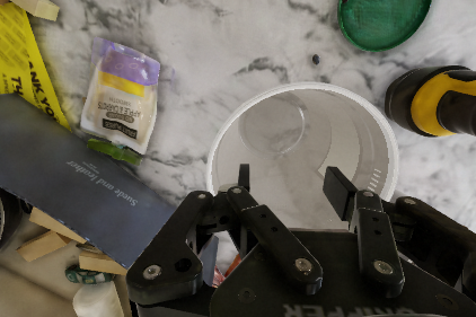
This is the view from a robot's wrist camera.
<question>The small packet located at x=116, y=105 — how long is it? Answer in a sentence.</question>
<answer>In real life, the small packet located at x=116, y=105 is about 0.110 metres long.</answer>
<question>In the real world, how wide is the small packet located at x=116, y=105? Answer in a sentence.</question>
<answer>The real width of the small packet located at x=116, y=105 is roughly 0.075 metres.</answer>
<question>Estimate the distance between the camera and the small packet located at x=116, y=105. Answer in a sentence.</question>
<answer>Looking through the camera, the small packet located at x=116, y=105 is about 0.233 metres away.</answer>
